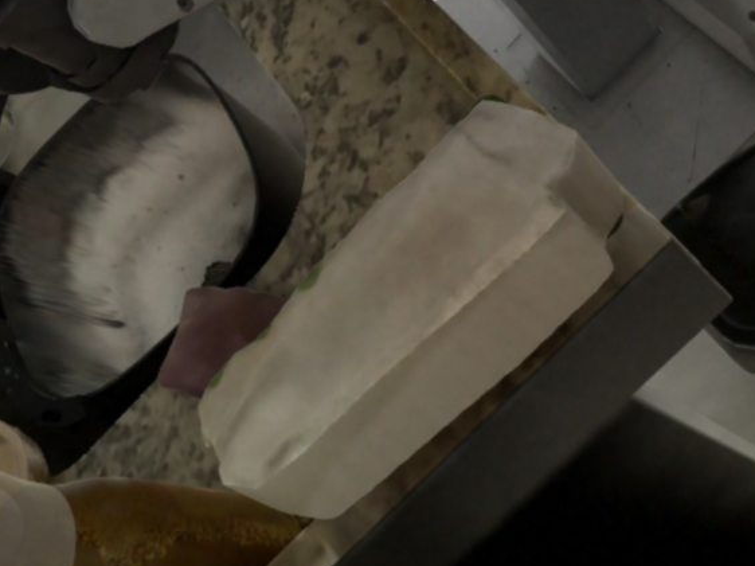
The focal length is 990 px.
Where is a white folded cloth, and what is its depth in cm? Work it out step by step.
Location: (499, 190)
Edges: (237, 491), (588, 146)
Apparent span = sqrt((588 - 237)^2 + (491 - 146)^2) = 492 px
Real span ≈ 17.7 cm
Depth = focal length * real span / apparent span = 990 * 17.7 / 492 = 35.6 cm
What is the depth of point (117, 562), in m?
0.408
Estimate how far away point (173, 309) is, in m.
0.821
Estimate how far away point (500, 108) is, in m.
0.379
